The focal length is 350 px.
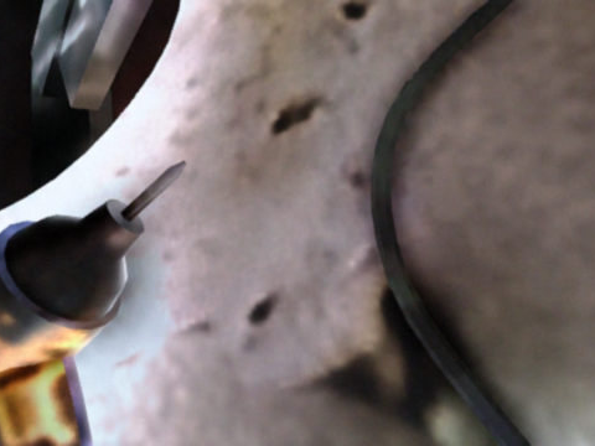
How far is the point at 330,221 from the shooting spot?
15.8 centimetres

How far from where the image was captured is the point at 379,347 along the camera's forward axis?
0.472 feet

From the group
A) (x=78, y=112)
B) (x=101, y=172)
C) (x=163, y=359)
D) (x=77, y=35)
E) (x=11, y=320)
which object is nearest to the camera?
(x=11, y=320)

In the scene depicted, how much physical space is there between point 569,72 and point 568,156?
3.4 centimetres

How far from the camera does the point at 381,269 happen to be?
5.87 inches

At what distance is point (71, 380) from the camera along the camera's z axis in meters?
0.143

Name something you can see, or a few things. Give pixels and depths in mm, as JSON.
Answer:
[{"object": "black power cord", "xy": [498, 421], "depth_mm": 123}]

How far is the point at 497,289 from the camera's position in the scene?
5.42 inches

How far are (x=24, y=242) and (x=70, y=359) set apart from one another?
5.7 centimetres

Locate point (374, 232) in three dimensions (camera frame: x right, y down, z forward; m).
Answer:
(0.031, 0.004, 0.148)

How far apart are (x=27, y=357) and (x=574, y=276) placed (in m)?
0.207

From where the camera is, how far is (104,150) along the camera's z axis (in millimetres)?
201

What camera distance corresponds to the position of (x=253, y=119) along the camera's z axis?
0.583 feet

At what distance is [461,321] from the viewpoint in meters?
0.138

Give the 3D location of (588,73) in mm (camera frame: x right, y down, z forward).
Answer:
(108, -56, 143)

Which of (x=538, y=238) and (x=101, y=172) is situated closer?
(x=538, y=238)

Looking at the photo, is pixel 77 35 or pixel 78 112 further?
pixel 78 112

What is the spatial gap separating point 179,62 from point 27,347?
16.2 centimetres
